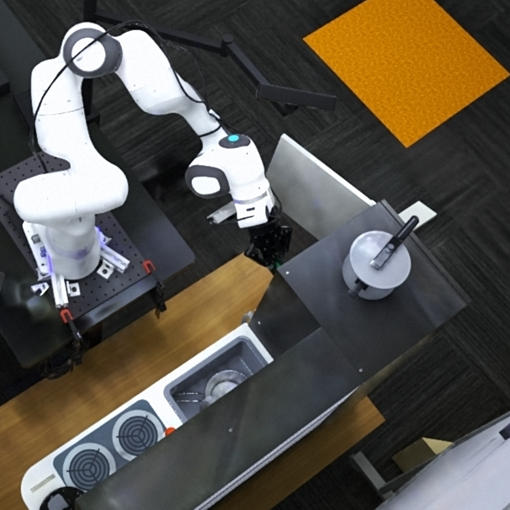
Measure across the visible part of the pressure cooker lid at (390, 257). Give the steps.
Actual size ≈ 11.8 cm
Opposite edges: (380, 231), (400, 284)
Size in pixels = √((400 − 380)² + (284 − 231)²) = 57 px
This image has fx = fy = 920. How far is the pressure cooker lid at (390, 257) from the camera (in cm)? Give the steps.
Depth = focal length × actual size / size in pixels = 920 × 11.8 / 57 = 190.5 cm
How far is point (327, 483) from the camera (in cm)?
288.1
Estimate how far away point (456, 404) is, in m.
3.049
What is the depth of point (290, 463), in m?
2.637
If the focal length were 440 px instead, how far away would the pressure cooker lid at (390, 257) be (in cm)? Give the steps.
Depth = focal length × actual size / size in pixels = 440 × 11.8 / 57 = 91.1 cm
